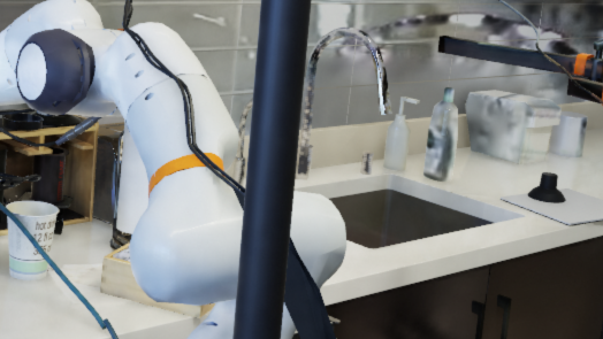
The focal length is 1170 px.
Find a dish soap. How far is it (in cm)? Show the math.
Location: (435, 161)
Opposite edges: (437, 181), (448, 87)
Size in the image = sqrt((448 - 437)^2 + (181 - 87)^2) = 95 px
Physical size: about 22.9 cm
Depth = focal length * physical size / size in the image = 1170 * 22.9 / 95 = 282.0 cm
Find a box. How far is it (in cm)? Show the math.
Location: (523, 140)
Opposite edges: (467, 120), (549, 134)
Size in the image = sqrt((549 - 467)^2 + (134 - 120)^2) = 83 px
Physical size: about 21.7 cm
Depth = focal length * physical size / size in the image = 1170 * 21.7 / 83 = 305.9 cm
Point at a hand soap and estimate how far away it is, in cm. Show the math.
Location: (397, 158)
Opposite edges: (392, 169), (407, 97)
Size in the image = sqrt((407 - 392)^2 + (169 - 97)^2) = 74 px
Physical size: about 18.3 cm
Depth = focal length * physical size / size in the image = 1170 * 18.3 / 74 = 289.3 cm
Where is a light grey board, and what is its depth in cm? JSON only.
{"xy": [589, 210], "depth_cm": 263.8}
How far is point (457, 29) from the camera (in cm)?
315.1
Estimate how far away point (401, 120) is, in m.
2.892
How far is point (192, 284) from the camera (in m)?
1.147
